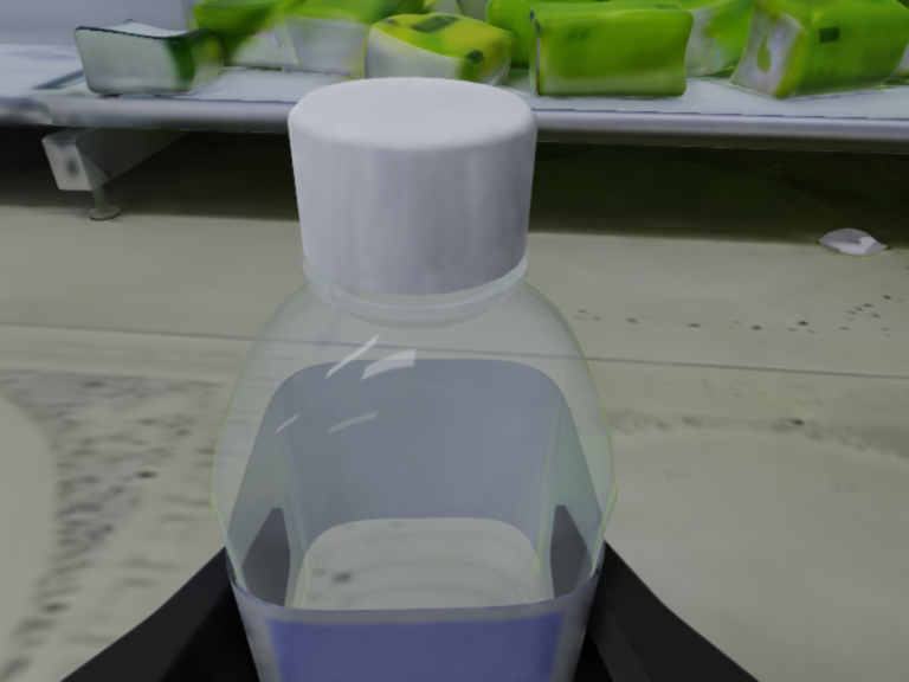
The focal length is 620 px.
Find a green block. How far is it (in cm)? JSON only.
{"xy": [595, 50], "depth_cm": 46.2}
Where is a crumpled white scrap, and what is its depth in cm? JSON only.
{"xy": [863, 245], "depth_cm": 52.5}
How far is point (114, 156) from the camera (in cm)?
58.2
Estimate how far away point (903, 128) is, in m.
0.44
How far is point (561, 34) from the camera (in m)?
0.46
